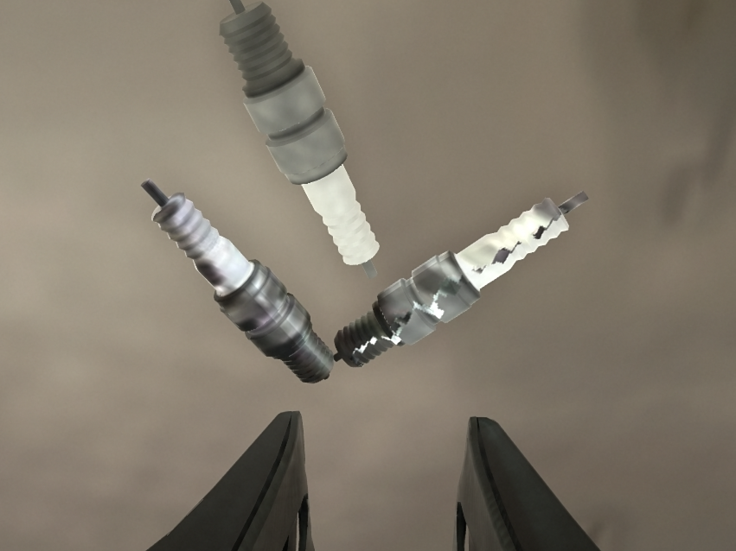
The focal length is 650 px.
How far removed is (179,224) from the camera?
0.17 metres

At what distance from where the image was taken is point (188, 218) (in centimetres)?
16.8

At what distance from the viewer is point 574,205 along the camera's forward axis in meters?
0.18

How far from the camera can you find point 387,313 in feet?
0.61

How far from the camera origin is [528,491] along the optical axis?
76 mm

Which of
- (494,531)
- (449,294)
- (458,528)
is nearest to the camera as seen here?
(494,531)

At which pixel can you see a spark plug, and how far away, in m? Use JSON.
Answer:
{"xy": [310, 360], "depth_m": 0.194}

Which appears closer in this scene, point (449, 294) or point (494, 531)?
point (494, 531)

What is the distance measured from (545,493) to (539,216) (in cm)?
11.4

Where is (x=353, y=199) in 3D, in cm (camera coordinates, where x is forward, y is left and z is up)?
(17.0, 0.4, 2.0)

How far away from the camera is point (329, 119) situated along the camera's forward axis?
0.16 meters

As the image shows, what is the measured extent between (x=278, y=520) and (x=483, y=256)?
12.0 centimetres

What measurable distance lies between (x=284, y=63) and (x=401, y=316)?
0.08 meters

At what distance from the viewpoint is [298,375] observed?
19.9 cm

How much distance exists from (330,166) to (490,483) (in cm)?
9.9

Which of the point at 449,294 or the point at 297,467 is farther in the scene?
the point at 449,294

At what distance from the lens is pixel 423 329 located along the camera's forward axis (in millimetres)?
188

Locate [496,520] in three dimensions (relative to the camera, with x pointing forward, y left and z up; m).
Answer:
(0.070, -0.014, -0.026)
